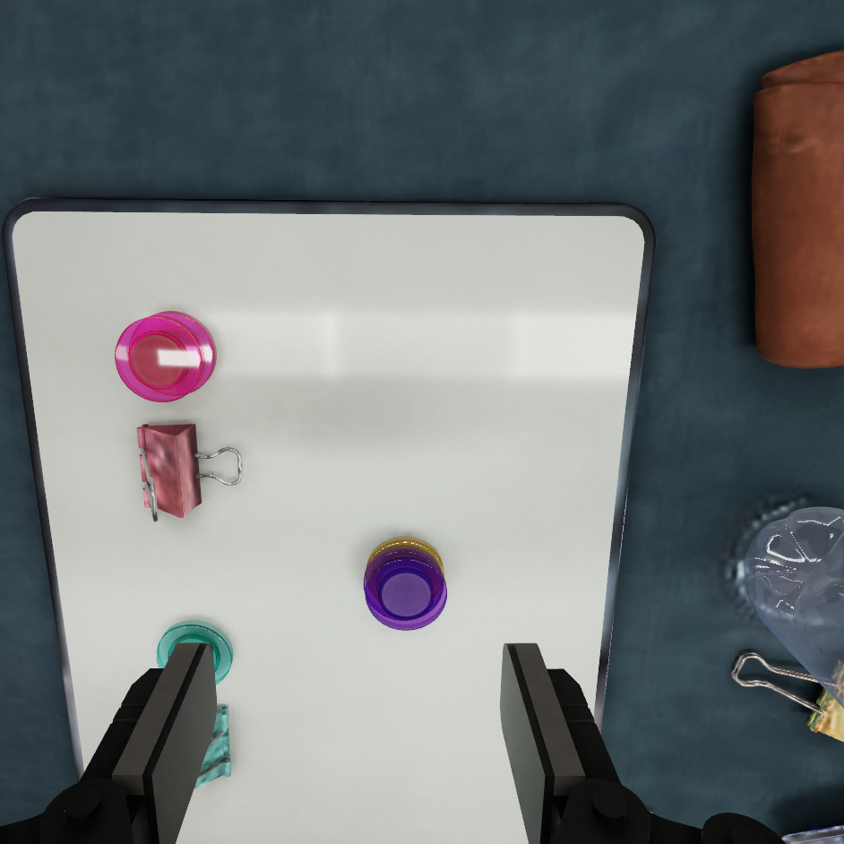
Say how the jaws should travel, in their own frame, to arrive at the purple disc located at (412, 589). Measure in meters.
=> Right by 0.016 metres; down by 0.035 metres; forward by 0.090 metres.
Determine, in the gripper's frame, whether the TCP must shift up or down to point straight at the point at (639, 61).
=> Up.
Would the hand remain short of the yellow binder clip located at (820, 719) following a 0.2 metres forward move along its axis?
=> No.
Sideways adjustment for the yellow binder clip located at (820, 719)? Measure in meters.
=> Right by 0.184 metres.
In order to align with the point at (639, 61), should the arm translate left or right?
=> Right.
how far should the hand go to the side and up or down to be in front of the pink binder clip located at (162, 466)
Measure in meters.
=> Left by 0.075 metres; up by 0.009 metres.
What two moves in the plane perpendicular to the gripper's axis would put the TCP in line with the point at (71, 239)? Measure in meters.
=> Left by 0.104 metres; up by 0.090 metres.
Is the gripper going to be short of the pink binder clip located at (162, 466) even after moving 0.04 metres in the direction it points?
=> Yes.
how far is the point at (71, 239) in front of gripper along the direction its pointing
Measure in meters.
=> Around 0.113 metres.
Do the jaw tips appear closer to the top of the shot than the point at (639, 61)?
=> No.
